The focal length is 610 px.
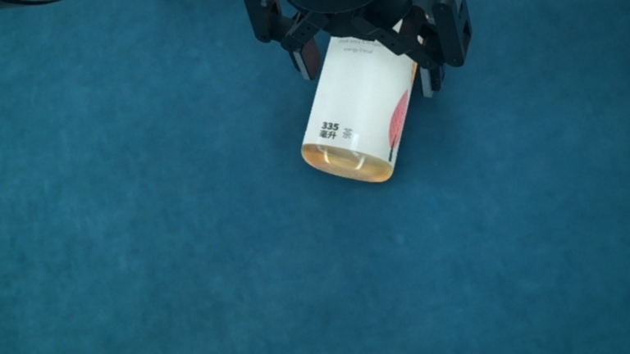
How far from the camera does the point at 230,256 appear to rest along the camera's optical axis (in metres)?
0.489

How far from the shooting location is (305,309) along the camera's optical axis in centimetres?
46.1

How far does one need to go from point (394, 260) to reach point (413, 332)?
5.2 cm

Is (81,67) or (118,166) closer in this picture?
(118,166)

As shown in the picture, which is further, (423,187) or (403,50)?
(423,187)

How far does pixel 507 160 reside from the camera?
43.9 centimetres

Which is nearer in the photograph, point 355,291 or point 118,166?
point 355,291

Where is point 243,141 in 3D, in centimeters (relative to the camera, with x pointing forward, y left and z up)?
(50.7, 6.0, 3.0)

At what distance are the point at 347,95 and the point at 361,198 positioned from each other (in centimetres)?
8.9

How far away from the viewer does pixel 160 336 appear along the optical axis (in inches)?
19.42

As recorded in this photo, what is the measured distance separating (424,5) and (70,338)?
0.397 metres

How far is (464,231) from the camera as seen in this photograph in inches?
17.23

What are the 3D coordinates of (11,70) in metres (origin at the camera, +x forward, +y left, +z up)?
(0.600, 0.299, 0.105)

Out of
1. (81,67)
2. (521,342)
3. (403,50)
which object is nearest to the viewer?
(403,50)

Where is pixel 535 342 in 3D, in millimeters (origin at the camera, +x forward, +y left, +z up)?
(409, -148, -112)

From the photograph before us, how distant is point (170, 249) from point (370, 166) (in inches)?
7.75

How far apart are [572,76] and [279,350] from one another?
295mm

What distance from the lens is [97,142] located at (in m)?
0.551

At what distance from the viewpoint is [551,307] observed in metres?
0.410

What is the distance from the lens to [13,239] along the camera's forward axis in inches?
21.95

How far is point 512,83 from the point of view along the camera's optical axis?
0.449 meters

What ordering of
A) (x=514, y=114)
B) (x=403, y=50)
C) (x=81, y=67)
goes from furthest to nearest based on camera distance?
1. (x=81, y=67)
2. (x=514, y=114)
3. (x=403, y=50)

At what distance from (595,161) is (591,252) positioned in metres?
0.064
